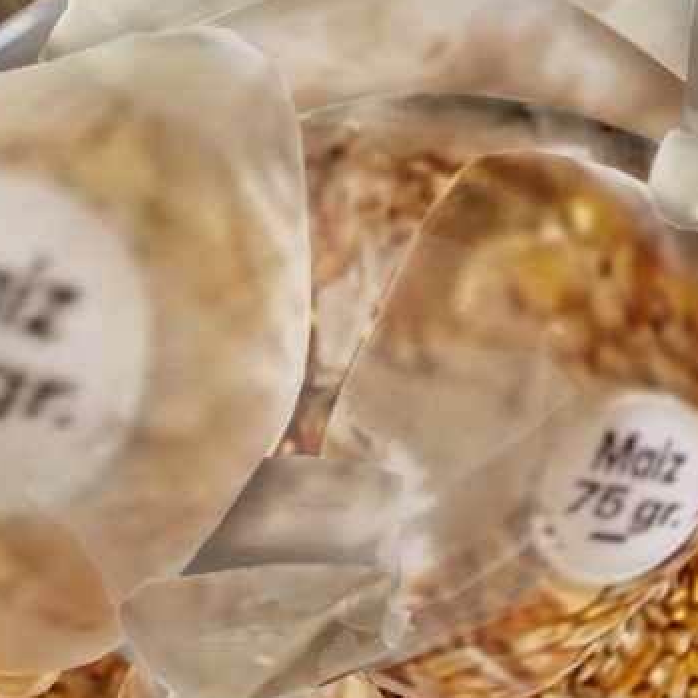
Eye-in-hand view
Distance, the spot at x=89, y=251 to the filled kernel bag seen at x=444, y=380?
~1.2 inches

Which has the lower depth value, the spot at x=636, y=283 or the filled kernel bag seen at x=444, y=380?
the filled kernel bag seen at x=444, y=380

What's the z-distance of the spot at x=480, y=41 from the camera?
~5.0 inches

